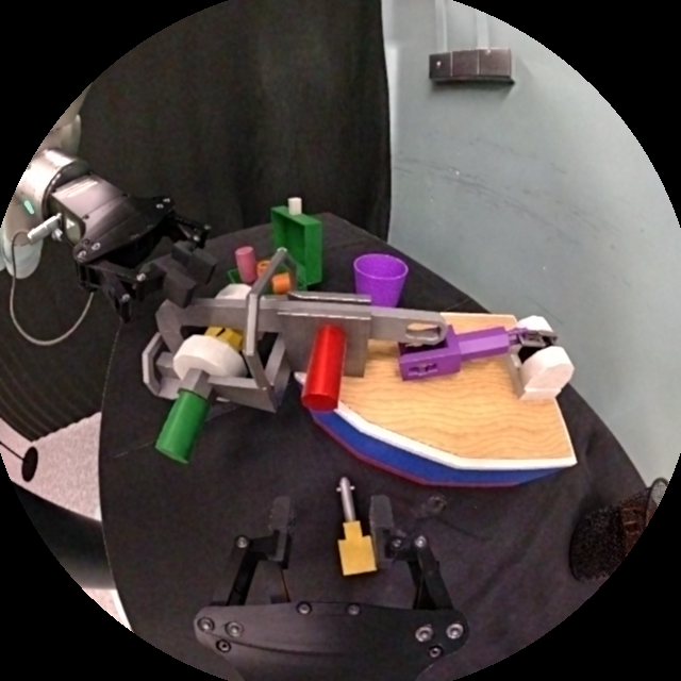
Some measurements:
Input: What is the true 3D distance from the spindle @ (186, 424) to the spot at (448, 297)? In metres, please.
Output: About 0.395 m.
Input: Find the distance between the long grey bar @ (384, 324) and the camera. In metres, please.
Output: I'd estimate 0.136 m.
Input: What's the front-to-back distance from the red pin @ (326, 393) to the spot at (360, 579), relative to the camera? In metres, please.
Output: Roughly 0.024 m.
Input: How far do you reckon the spot at (265, 344) is from the red pin @ (326, 393)? In metres, please.
Output: roughly 0.221 m
Input: Give the depth of the white faceted disc @ (201, 358) relative to the camera. In metres, please.
Output: It's 0.124 m away.
Input: Which is nearer in depth, the spindle @ (186, 424) or the key pin @ (354, 552)?
Output: The spindle, it seems.
Input: What is the distance between the camera and the toy boat @ (492, 405)? In metres, please.
Output: That's 0.143 m.
Input: depth of the spot at (400, 299)
In metres, please.
Output: The camera is 0.373 m from the spot at (400, 299).
